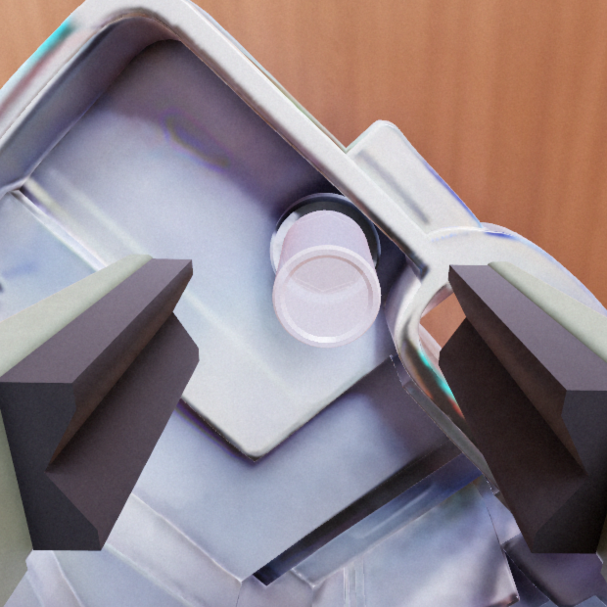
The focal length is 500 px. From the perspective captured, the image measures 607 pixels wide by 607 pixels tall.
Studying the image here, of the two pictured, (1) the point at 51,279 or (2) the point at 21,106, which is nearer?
(2) the point at 21,106

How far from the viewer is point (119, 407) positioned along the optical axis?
71 mm

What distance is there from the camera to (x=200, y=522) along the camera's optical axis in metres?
0.247

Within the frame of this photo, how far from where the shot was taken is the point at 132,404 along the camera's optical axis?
7.4cm

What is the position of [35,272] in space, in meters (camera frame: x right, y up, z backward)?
(-0.092, 0.010, -0.178)

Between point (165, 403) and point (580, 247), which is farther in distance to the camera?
point (580, 247)

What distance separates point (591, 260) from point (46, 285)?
0.230 metres

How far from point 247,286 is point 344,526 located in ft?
0.474

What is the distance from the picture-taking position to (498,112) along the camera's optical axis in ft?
0.687

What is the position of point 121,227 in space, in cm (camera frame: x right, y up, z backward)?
(-6.2, 2.6, -17.8)

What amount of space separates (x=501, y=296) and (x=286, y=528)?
20.7 centimetres

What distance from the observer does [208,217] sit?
17.6 centimetres

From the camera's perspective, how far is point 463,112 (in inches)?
8.27

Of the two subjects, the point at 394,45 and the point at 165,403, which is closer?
the point at 165,403

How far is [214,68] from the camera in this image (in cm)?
13.6

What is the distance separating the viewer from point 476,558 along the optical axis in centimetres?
22.8

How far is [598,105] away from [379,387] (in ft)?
0.490
